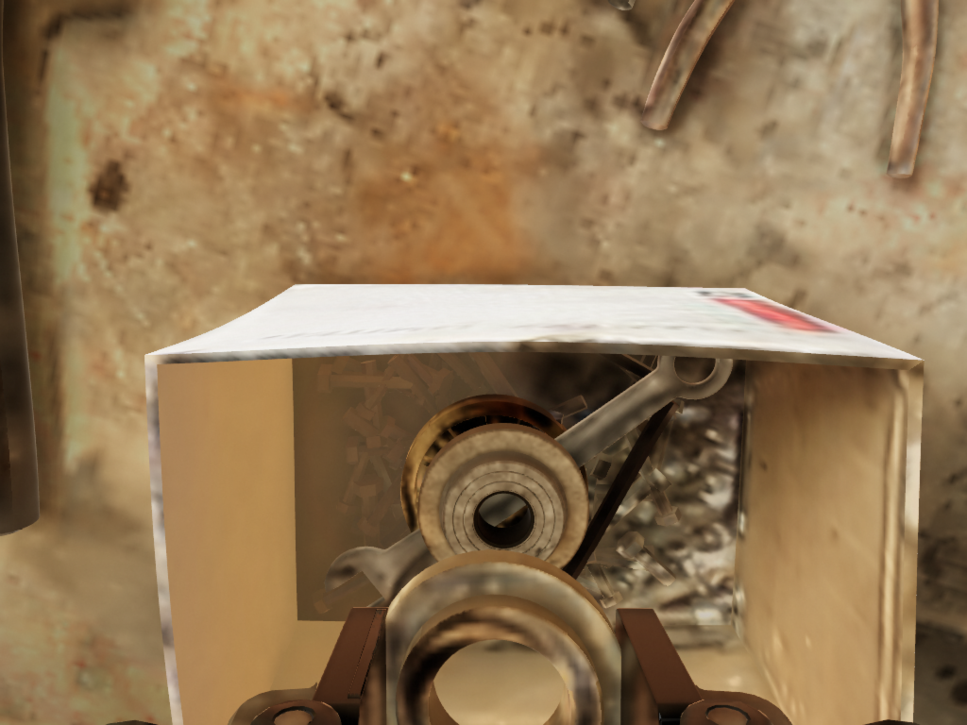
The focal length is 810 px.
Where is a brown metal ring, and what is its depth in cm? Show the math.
Position in the image: (585, 663)
Edge pixels: (386, 637), (615, 637)
Apparent span = 615 − 386 = 229 px
Actual span ≈ 4.0 cm
Distance from the camera = focal length × actual span / apparent span = 810 × 4.0 / 229 = 14.1 cm
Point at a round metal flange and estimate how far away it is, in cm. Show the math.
Position in the image: (534, 456)
Edge pixels: (420, 489), (588, 498)
Apparent span = √((588 − 420)² + (498 − 489)²) = 168 px
Actual span ≈ 5.6 cm
Distance from the camera = focal length × actual span / apparent span = 810 × 5.6 / 168 = 27.0 cm
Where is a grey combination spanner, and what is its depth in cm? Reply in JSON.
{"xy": [661, 379], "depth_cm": 27.2}
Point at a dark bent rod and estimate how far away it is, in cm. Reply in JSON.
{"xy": [580, 557], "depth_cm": 29.4}
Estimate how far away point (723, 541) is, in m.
0.306
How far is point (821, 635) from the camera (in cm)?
23.0
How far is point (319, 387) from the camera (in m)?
0.286
